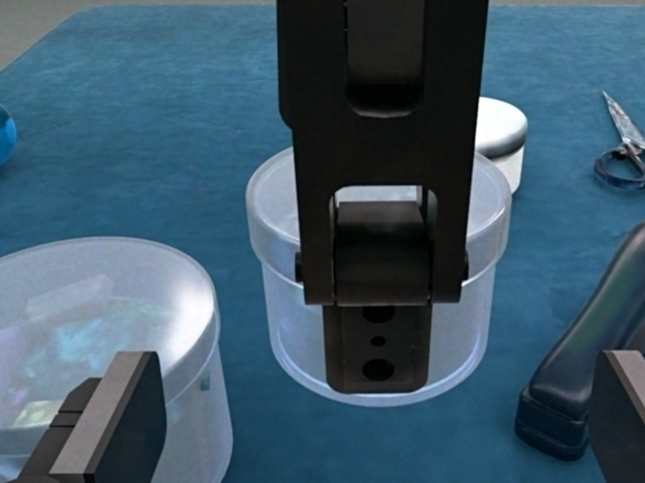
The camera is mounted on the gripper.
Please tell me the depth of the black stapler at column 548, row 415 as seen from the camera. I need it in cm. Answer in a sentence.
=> The black stapler at column 548, row 415 lies at roughly 27.3 cm from the camera.
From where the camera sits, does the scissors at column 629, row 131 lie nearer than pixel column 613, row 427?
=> nope
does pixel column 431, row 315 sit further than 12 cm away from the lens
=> yep
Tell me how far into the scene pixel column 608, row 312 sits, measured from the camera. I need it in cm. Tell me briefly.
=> Pixel column 608, row 312 is at a depth of 28.8 cm.
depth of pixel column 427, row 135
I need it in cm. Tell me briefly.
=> Pixel column 427, row 135 sits 9.7 cm from the camera.
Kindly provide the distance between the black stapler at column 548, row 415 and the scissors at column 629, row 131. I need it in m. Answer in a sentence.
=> The distance separating the black stapler at column 548, row 415 and the scissors at column 629, row 131 is roughly 0.308 m.
